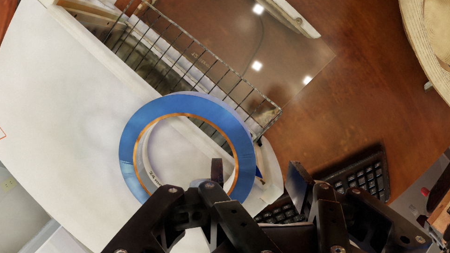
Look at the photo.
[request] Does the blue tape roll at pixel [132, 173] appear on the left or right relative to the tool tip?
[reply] left
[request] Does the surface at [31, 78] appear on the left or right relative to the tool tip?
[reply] left
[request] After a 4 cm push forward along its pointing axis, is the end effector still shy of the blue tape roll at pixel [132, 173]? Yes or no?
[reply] no
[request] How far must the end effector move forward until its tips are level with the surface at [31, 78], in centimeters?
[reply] 5.9
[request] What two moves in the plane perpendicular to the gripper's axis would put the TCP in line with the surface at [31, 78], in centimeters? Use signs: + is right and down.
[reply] (-21.9, -8.0)
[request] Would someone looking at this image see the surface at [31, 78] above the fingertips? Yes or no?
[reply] yes
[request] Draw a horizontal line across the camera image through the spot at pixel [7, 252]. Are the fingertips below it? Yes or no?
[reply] no
